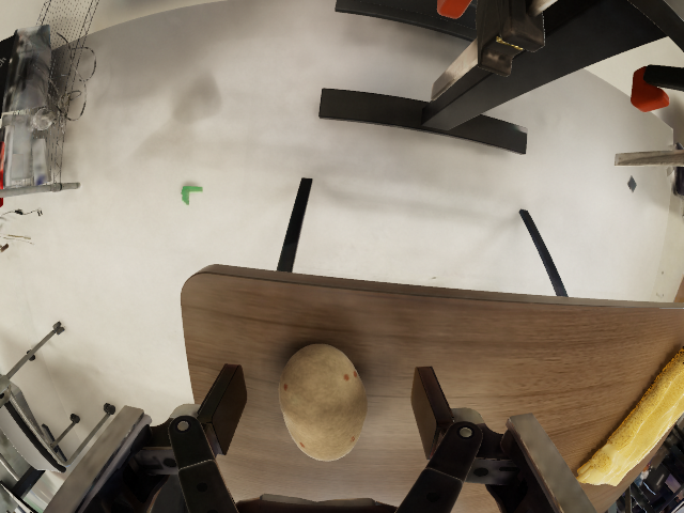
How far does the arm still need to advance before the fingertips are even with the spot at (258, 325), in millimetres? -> 8
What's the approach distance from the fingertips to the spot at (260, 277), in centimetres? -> 1.1
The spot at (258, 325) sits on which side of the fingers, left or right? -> left
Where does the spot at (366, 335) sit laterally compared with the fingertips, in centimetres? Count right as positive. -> 1.8
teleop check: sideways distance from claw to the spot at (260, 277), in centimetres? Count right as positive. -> -3.1
